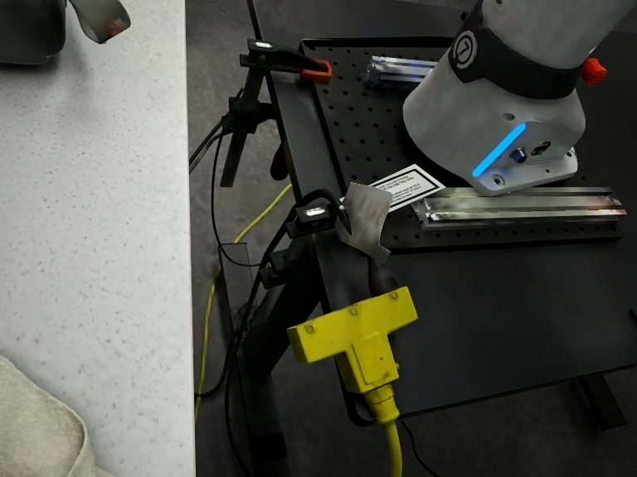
**Question:** Estimate depth: the tag @ (371, 208).
Options: 11 centimetres | 42 centimetres | 83 centimetres | 21 centimetres
**Answer:** 42 centimetres

**Question:** distance camera the power splitter @ (325, 338)
Options: 41 centimetres | 60 centimetres
**Answer:** 41 centimetres

**Question:** I wonder if the spot at (222, 195) is further away from the camera than the spot at (307, 367).
Options: No | Yes
**Answer:** Yes

